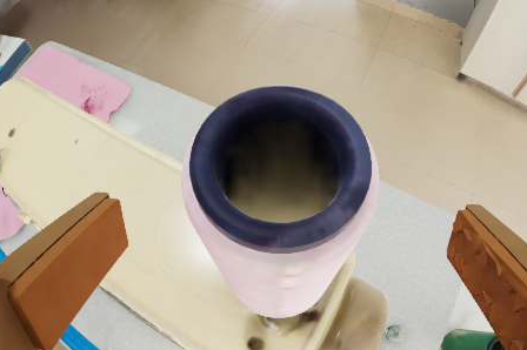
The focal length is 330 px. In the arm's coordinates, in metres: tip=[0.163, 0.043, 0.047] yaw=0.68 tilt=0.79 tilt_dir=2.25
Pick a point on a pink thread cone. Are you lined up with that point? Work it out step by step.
Pink thread cone: at (281, 207)
Where the gripper would land if lowered vertically: (287, 281)
Error right in the picture: about -0.003 m
Error up in the picture: about 0.026 m
Picture right, in the arm's axes = (cos(yaw), sin(yaw)) = (cos(0.68), sin(0.68)) = (0.778, 0.629)
Picture up, in the arm's axes = (-sin(yaw), cos(yaw)) = (-0.629, 0.778)
Move = error right * picture right + error up * picture up = -0.003 * (0.778, 0.629) + 0.026 * (-0.629, 0.778) = (-0.019, 0.018) m
New position = tip + move = (0.163, 0.043) + (-0.019, 0.018) = (0.144, 0.061) m
Length of the move = sqrt((-0.019)^2 + 0.018^2) = 0.026 m
Lined up (within 0.02 m)? 0.026 >= 0.02, so no
